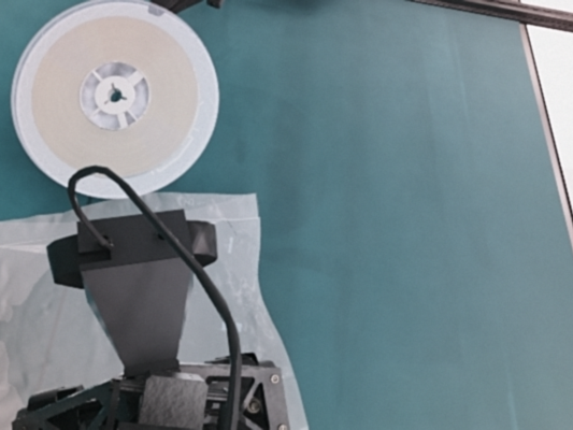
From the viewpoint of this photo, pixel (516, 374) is 528 mm away.
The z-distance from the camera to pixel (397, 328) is 535 mm.
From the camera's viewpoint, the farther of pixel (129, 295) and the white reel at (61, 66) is the white reel at (61, 66).
